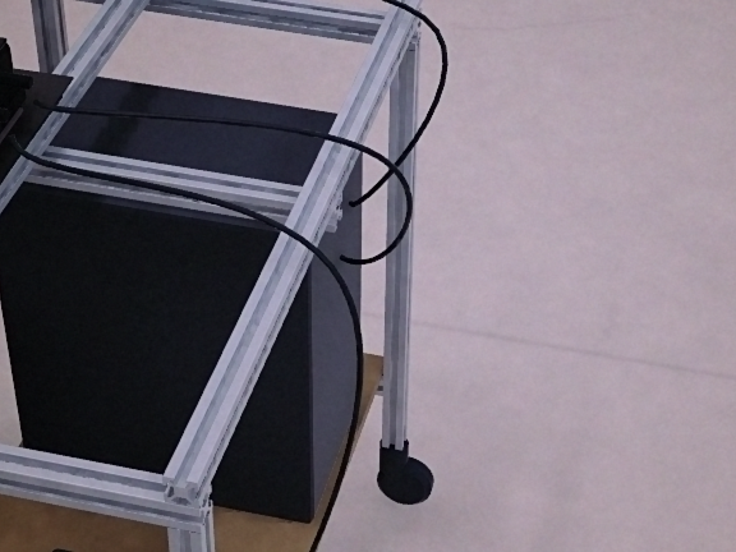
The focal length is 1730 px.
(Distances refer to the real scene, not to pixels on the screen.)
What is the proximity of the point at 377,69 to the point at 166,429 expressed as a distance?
34.4 centimetres

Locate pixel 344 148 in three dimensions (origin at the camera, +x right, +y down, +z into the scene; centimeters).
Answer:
(-1.6, -8.6, 117.5)

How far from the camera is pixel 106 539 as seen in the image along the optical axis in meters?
1.406

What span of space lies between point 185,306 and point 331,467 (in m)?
0.233

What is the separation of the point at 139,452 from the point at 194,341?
0.143m

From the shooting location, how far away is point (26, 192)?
1.270m

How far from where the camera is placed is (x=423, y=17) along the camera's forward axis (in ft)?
4.211

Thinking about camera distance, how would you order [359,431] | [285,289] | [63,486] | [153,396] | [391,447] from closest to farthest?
1. [63,486]
2. [285,289]
3. [153,396]
4. [359,431]
5. [391,447]

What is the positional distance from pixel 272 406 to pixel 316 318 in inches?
3.50

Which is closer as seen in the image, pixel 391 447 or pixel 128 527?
pixel 128 527

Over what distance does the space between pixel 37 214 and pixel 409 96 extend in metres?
0.307

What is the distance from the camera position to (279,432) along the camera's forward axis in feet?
4.455

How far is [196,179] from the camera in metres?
1.187

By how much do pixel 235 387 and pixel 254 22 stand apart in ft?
1.517

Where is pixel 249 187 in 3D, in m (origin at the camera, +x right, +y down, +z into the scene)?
(-0.080, -0.060, 1.180)

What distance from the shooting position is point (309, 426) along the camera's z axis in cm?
134.7

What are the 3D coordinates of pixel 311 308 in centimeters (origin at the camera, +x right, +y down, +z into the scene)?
(-4.2, 2.4, 127.6)

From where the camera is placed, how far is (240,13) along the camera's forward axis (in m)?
1.375

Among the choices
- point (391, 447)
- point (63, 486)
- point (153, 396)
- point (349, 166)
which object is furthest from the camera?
point (391, 447)

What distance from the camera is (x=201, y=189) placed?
46.18 inches

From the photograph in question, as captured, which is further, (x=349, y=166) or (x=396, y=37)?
(x=396, y=37)

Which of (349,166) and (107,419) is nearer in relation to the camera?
(349,166)

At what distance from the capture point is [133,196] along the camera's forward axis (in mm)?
1192
